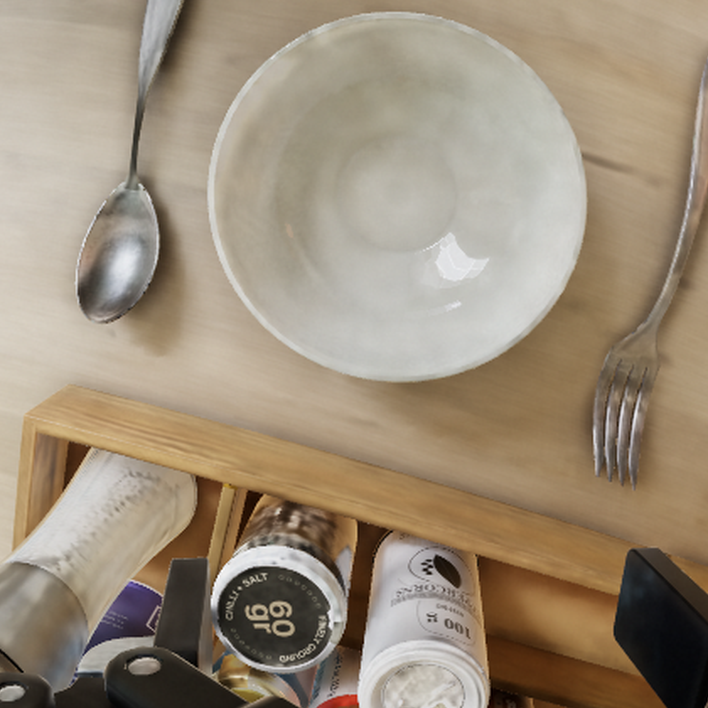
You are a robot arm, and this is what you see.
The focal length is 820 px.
Say the depth of the white bowl seen at (344, 208). Roughly is fine. Say it as you would aloud.
fourteen inches
Find the depth of the white spice shaker seen at (439, 649). Roughly is fine. Say it as you would aloud.
eleven inches
Does the point at (455, 272) sit beyond the 20 inches mark from the camera?
no
